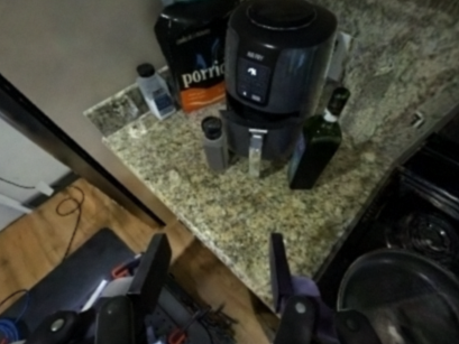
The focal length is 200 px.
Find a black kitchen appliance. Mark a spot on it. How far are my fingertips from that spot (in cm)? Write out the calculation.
Where the fingertips would meet: at (219, 237), depth ≈ 13.0 cm
Black kitchen appliance: at (277, 33), depth ≈ 41.9 cm
Forward = object depth − fingertip depth = 41.9 − 13.0 = 28.9 cm
Right of the fingertips ≈ 8.9 cm
Down from the fingertips ≈ -36.2 cm
Total distance = √(forward² + right² + down²) = √(28.9² + 8.9² + (-36.2)²) = 47.2 cm
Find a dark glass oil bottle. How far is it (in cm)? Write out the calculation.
Position in the image: (304, 172)
Edges: (296, 144), (332, 157)
Apparent span = √((332 − 296)² + (157 − 144)²) = 38 px
Physical span ≈ 8.9 cm
Distance = focal length × physical span / apparent span = 200 × 8.9 / 38 = 46.8 cm
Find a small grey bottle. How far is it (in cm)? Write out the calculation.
Position in the image: (219, 149)
Edges: (205, 155), (227, 149)
Apparent span = √((227 − 205)² + (155 − 149)²) = 23 px
Physical span ≈ 6.6 cm
Distance = focal length × physical span / apparent span = 200 × 6.6 / 23 = 57.4 cm
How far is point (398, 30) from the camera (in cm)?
45.2
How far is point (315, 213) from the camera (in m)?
0.576
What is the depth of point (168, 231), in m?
1.500
